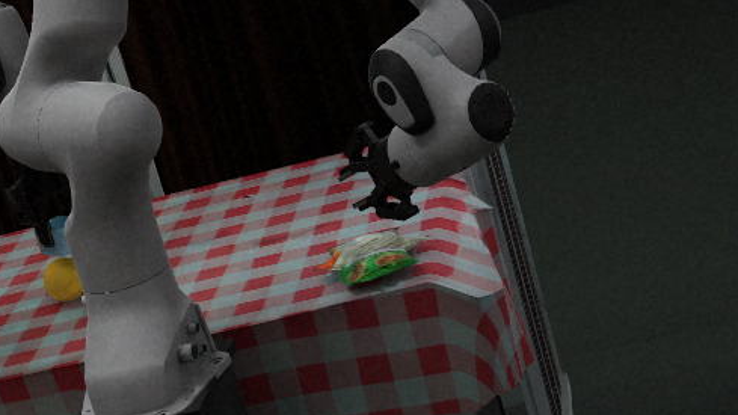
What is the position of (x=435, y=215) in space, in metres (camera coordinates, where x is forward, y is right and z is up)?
(2.909, 0.092, -0.010)

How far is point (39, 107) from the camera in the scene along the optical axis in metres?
2.472

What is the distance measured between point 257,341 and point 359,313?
139mm

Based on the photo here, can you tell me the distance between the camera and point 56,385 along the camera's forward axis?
9.084ft

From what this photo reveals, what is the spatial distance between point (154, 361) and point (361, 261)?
0.372 metres

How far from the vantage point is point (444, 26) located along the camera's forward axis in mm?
2473

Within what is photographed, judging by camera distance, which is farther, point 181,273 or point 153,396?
point 181,273

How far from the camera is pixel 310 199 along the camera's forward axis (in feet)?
10.241

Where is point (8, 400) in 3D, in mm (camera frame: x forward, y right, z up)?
(2782, -477, -255)

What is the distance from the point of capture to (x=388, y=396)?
2.745 metres

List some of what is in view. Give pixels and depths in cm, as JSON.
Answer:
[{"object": "snack bag", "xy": [387, 258], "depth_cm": 273.0}]

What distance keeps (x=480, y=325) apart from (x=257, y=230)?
1.583 ft

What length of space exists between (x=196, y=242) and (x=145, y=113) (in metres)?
0.684

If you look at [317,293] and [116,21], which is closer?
[116,21]

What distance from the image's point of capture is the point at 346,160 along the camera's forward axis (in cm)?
325.3

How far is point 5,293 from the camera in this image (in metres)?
3.102

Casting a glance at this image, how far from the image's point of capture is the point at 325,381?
107.78 inches
